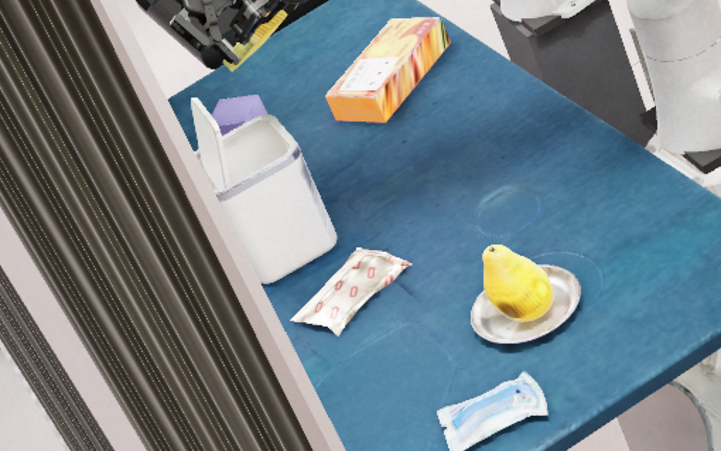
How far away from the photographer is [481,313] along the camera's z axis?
2371 millimetres

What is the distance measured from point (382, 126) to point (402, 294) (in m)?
0.41

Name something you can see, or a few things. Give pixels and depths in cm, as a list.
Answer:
- foil snack packet (358, 273): 251.2 cm
- yellow pear (508, 273): 228.9 cm
- orange biscuit box (379, 81): 281.7 cm

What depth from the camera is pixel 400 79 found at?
283.1 centimetres

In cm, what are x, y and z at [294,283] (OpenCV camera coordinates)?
(-9.0, 7.9, 257.8)

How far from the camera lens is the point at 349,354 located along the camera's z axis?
241.3 cm

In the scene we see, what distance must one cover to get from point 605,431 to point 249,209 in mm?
566

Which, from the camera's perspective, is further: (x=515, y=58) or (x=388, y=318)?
(x=515, y=58)

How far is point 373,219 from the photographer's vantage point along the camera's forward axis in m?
2.63

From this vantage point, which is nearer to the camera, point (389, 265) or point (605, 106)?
point (389, 265)

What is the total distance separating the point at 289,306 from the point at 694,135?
1.909 ft

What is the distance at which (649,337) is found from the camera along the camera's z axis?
7.316 feet

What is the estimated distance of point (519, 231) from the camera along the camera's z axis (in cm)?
248.4

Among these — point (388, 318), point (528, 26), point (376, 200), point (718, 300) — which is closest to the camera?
point (718, 300)

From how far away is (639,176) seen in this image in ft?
8.14

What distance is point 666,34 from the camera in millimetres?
2369

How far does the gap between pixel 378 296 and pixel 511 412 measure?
0.35 metres

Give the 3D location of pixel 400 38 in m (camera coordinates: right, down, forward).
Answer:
(0.062, -0.285, 2.892)
